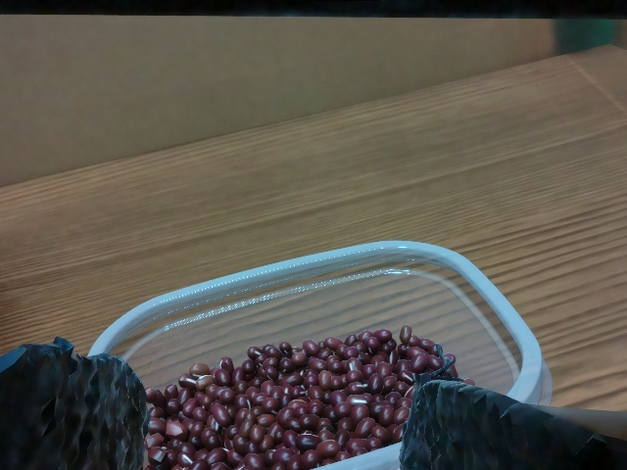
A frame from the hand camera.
Query: What's the spatial distance between the spot at pixel 128,441 and the beans @ 402,348? Reply in plain English.
Result: The actual distance between the spot at pixel 128,441 and the beans @ 402,348 is close to 22.0 cm.
Query: Work out how far the spot at pixel 522,238 is from the spot at pixel 93,307. Reply in plain English.
Result: A string stretched from the spot at pixel 522,238 to the spot at pixel 93,307 would measure 26.6 cm.
Query: Please report the distance between the lens and the beans @ 402,348. Reply in plain English.
Result: From where the picture was taken, the beans @ 402,348 is about 30.2 cm away.
Query: I'd like the distance from the camera to the spot at pixel 128,441. Reply in plain English.
Result: Relative to the camera, the spot at pixel 128,441 sits at a depth of 9.3 cm.
Query: The spot at pixel 603,222 and the spot at pixel 235,233: distance? Reply in plain English.
Result: Taking depth into account, the spot at pixel 603,222 and the spot at pixel 235,233 are 23.8 cm apart.
Query: Is the spot at pixel 93,307 or the spot at pixel 234,159 the nearer one? Reply in plain English.
Result: Checking the spot at pixel 93,307 against the spot at pixel 234,159, the one with less depth is the spot at pixel 93,307.
Query: Say the depth of the spot at pixel 189,77. Reply in plain English.
Result: The camera is separated from the spot at pixel 189,77 by 58.7 cm.
Query: I want to know how far the spot at pixel 234,159 is from the spot at pixel 189,77. Reply in plain English.
Result: From the spot at pixel 234,159 to the spot at pixel 189,77 it is 8.4 cm.
